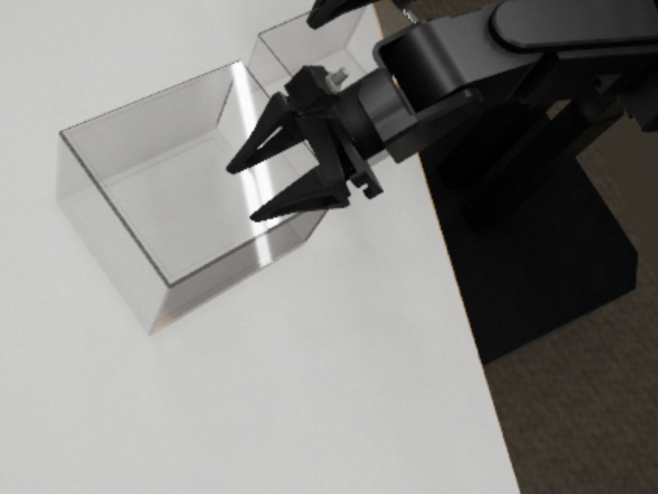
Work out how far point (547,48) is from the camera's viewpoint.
59 centimeters
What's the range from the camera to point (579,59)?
60 centimeters
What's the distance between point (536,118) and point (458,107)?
83 centimeters
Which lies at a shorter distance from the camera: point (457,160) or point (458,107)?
point (458,107)
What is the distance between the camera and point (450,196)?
149 centimeters
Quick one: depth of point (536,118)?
136 centimeters
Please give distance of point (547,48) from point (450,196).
91 centimeters
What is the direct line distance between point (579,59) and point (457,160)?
85 centimeters
